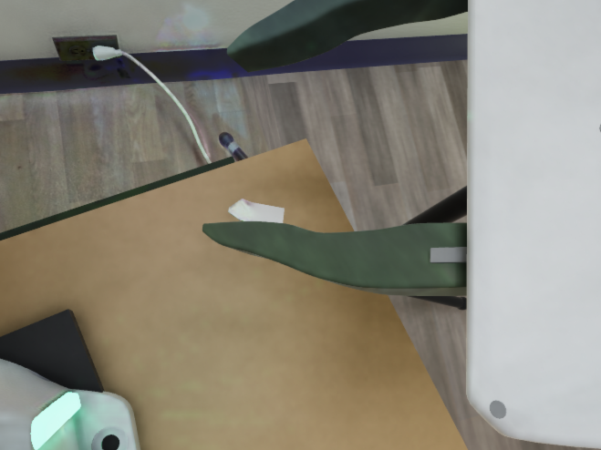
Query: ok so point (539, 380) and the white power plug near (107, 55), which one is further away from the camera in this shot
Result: The white power plug near (107, 55)
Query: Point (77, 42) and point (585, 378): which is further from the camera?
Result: Point (77, 42)
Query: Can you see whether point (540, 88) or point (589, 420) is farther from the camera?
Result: Point (540, 88)
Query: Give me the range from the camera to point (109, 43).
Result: Roughly 99.2 centimeters
